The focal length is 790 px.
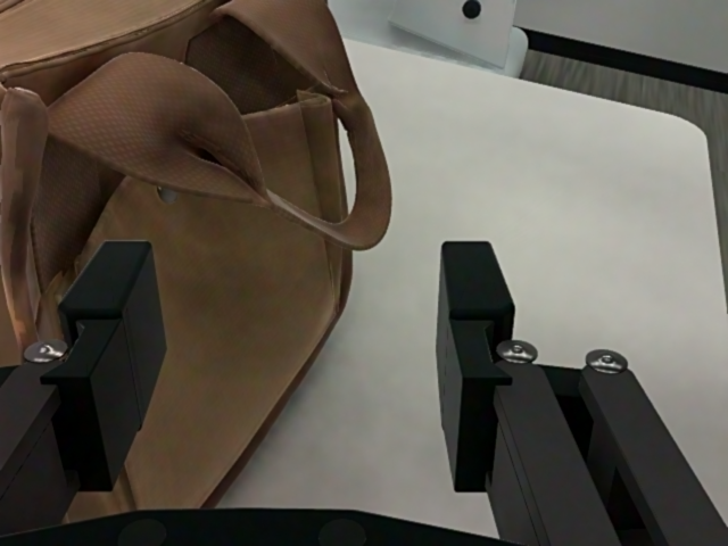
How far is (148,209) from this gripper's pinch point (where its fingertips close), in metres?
0.203

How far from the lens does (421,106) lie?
67.8cm

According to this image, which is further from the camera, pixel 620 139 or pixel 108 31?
pixel 620 139

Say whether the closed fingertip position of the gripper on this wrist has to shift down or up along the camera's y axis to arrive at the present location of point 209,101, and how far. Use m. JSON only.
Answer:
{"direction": "up", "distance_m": 0.060}

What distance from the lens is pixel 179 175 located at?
246mm

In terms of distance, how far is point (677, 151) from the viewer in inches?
26.33

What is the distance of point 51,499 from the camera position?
0.087m

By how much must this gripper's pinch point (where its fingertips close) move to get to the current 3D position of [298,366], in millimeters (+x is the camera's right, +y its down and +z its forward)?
(-23, 42, 277)

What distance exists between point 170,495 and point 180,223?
0.108 metres

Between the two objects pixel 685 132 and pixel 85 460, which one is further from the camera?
pixel 685 132

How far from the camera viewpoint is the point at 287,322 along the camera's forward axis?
0.380m

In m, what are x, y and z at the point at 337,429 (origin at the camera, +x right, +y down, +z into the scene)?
(-0.013, 0.077, 0.390)

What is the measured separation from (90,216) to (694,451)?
31.6 cm

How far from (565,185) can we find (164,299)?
0.383 m

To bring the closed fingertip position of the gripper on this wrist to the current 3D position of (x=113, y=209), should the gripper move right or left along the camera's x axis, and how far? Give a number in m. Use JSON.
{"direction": "left", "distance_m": 0.079}

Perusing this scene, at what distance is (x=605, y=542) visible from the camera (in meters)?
0.068

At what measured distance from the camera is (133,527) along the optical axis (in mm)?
64

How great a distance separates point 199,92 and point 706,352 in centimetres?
35.1

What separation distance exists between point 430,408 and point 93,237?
0.685 ft

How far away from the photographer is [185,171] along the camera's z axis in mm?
249

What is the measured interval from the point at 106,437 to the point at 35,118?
0.114m

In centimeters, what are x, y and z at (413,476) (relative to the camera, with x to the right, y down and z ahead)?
(2.3, 9.6, 37.3)

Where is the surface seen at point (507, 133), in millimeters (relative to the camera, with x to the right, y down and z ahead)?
(120, -116, 658)

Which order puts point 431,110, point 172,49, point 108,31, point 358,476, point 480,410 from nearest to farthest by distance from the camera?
point 480,410 → point 108,31 → point 172,49 → point 358,476 → point 431,110

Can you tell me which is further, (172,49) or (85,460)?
(172,49)

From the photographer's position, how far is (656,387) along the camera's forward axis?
1.446 feet

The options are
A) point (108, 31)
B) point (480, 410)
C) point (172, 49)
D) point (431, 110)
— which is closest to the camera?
point (480, 410)
